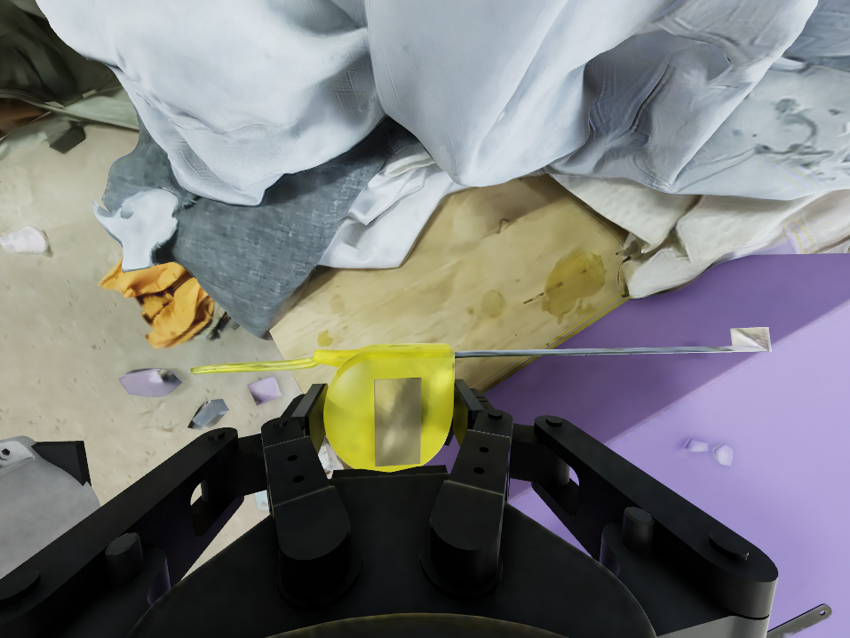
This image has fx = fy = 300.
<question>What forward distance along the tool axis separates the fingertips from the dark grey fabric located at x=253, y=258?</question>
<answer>15.5 centimetres</answer>
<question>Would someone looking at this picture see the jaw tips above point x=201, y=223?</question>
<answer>no</answer>
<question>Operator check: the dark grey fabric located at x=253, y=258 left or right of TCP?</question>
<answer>left</answer>
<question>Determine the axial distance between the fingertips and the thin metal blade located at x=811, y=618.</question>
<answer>1.4 centimetres</answer>
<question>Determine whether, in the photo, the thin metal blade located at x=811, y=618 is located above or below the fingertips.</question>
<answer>below</answer>
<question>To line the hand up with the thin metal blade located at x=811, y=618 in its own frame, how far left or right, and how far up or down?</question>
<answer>28.0 centimetres to the right; 16.5 centimetres down</answer>
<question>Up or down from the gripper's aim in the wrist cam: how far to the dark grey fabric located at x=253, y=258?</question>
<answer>7.6 centimetres up</answer>
